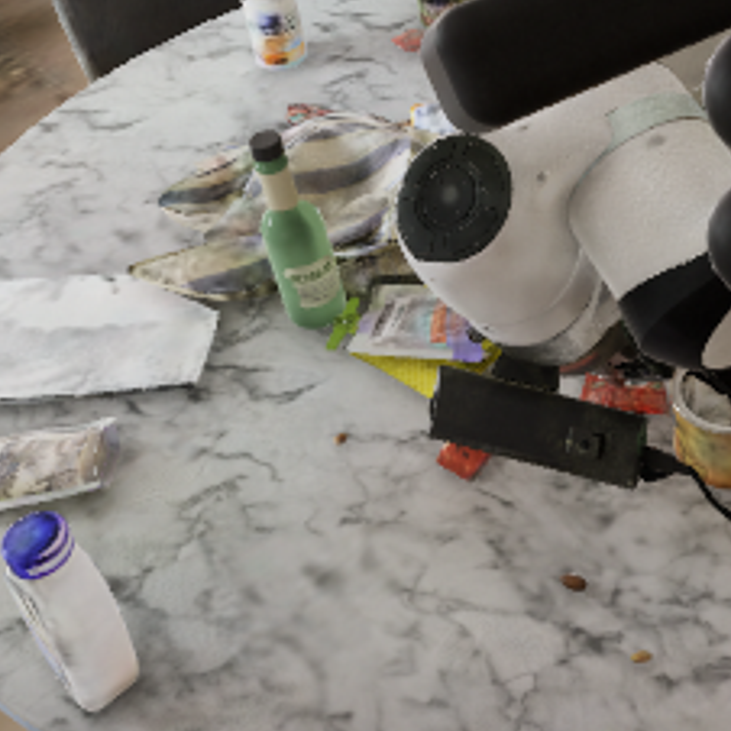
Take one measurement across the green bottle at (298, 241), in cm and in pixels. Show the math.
Physical span: about 4.8 cm
Opposite edges: (265, 251), (326, 234)
Span in the image = sqrt((326 - 265)^2 + (251 - 234)^2) = 63 px
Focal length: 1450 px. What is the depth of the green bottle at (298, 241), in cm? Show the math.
Distance from the camera = focal length * physical span / span in the image = 1450 * 4.8 / 63 = 110.5 cm
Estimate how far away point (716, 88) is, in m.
0.372
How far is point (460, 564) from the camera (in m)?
0.973
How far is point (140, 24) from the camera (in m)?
1.956
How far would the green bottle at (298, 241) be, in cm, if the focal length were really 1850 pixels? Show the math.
Distance from the camera = focal length * physical span / span in the image = 1850 * 4.8 / 63 = 141.0 cm
